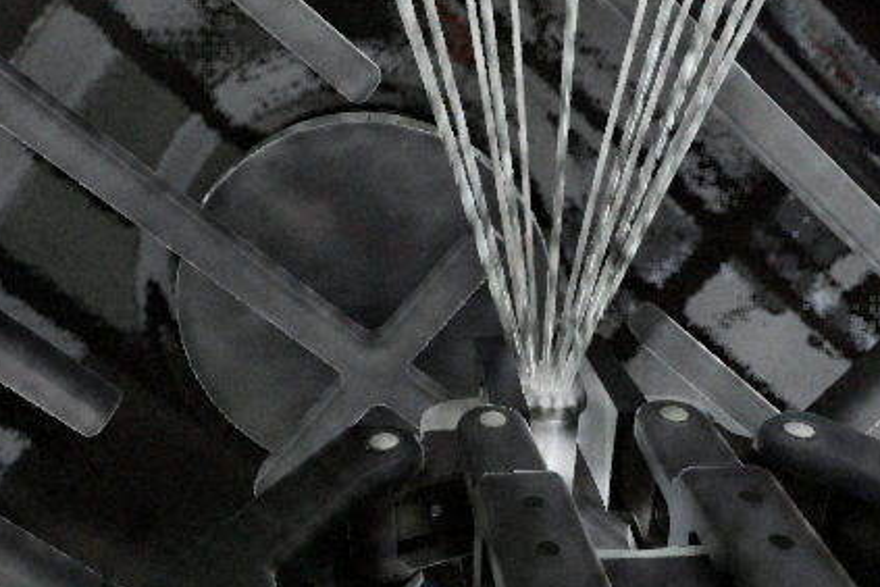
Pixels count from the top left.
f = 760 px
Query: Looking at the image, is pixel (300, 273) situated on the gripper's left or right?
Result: left
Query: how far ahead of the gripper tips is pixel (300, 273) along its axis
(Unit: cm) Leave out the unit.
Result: 4.3
